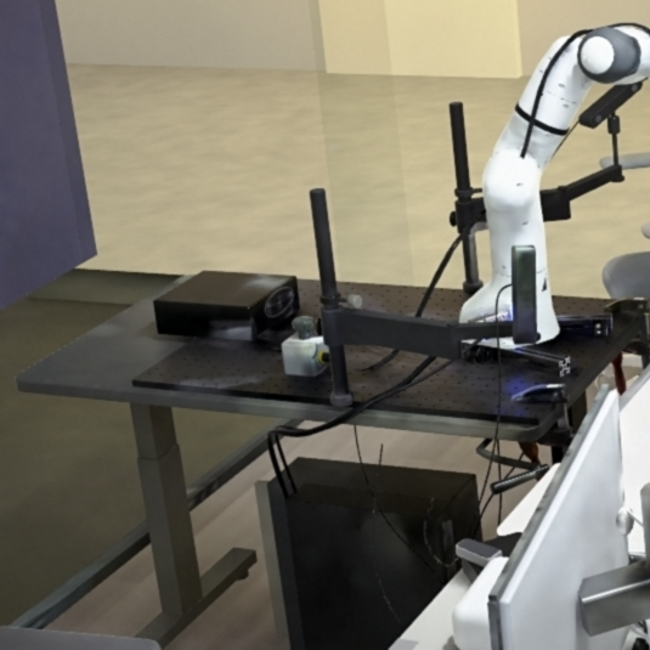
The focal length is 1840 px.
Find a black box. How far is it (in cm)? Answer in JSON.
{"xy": [276, 297], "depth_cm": 398.6}
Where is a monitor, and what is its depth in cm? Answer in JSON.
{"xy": [570, 563], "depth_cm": 222.6}
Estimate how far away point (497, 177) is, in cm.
351.4
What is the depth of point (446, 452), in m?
5.167
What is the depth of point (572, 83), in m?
3.507
